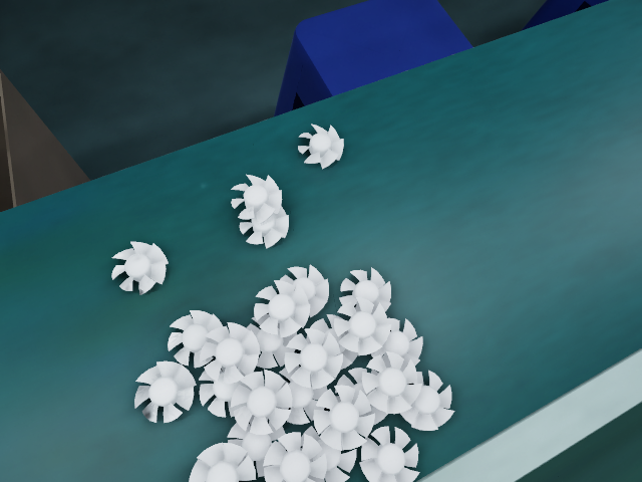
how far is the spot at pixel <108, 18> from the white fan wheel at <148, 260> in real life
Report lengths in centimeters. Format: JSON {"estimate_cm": 140.0}
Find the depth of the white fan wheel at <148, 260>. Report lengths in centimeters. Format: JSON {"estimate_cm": 37.5}
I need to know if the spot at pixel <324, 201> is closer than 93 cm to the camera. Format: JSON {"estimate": true}
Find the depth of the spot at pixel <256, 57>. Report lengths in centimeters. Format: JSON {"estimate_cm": 142.0}
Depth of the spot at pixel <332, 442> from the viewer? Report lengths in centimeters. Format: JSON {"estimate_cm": 32.2}
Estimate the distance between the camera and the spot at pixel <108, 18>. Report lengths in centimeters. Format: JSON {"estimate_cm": 143.7}
